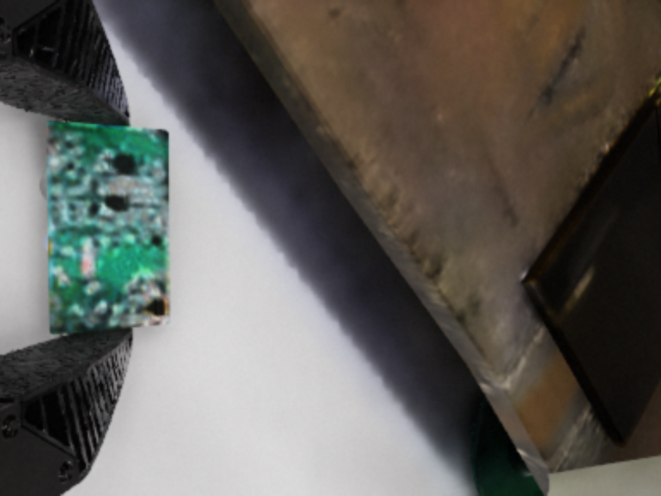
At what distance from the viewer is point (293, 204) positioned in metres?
0.24

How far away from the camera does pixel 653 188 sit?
8.85 inches

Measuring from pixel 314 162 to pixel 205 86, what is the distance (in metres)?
0.05

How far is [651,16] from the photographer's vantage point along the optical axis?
22.9 cm

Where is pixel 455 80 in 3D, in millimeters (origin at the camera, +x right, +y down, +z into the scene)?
(33, -44, 173)

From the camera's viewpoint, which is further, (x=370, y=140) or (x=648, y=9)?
(x=648, y=9)

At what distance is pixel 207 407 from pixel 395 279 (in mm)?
94

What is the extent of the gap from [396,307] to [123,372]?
126mm

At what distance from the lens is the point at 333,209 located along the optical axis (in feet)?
0.84

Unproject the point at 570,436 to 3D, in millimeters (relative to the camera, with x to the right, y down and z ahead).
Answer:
(77, 60, 208)

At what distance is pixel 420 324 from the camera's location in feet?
0.93

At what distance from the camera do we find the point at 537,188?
195 millimetres

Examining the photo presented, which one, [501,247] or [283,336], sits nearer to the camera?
[501,247]

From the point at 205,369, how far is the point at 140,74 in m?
0.10

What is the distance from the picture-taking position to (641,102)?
22.7 cm

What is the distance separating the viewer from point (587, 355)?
20.5 centimetres

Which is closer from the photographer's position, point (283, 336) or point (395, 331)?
point (283, 336)
